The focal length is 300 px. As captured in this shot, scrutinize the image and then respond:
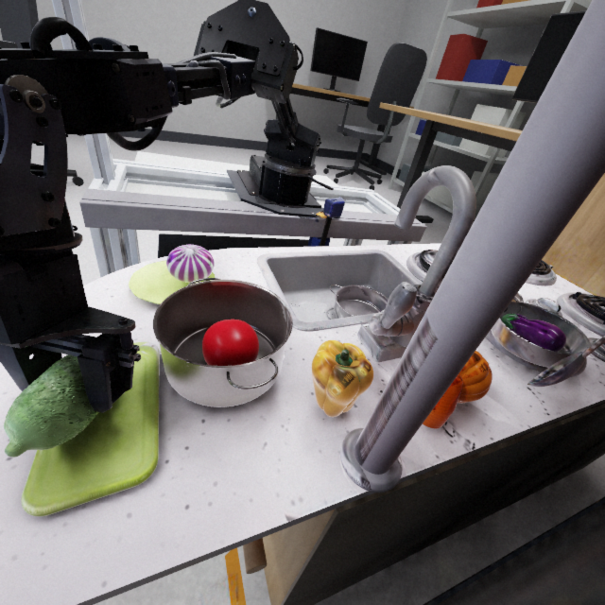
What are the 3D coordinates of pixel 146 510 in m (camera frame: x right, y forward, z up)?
(-0.098, 0.186, -0.130)

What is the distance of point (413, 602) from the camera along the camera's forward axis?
56.9 centimetres

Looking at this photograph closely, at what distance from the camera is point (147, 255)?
1388 millimetres

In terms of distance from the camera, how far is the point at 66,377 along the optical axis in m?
0.186

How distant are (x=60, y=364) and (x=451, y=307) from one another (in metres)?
0.235

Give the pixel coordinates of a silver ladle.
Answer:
[571,368]

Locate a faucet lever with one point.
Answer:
(401,304)

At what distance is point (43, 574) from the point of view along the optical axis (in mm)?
157

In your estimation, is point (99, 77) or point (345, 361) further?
point (345, 361)

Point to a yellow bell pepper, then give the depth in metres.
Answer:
(335, 373), 0.223 metres

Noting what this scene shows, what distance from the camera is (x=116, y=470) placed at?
19.4 centimetres

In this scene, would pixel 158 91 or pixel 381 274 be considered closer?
pixel 158 91

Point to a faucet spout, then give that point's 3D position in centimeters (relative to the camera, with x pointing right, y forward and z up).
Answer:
[458, 188], at (13.7, 26.1, 10.0)

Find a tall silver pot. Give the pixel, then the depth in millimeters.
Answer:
(216, 383), 225 millimeters

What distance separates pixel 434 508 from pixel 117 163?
30.95 inches

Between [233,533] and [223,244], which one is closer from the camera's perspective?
[233,533]

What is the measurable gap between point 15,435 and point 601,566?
0.990ft

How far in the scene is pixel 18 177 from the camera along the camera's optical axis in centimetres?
13.0

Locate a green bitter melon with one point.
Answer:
(42, 415)

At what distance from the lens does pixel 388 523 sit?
306mm

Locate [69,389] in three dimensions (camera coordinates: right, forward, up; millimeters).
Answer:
(-143, 183, -54)

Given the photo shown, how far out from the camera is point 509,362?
0.357 meters

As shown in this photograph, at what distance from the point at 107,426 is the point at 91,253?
1.403 metres
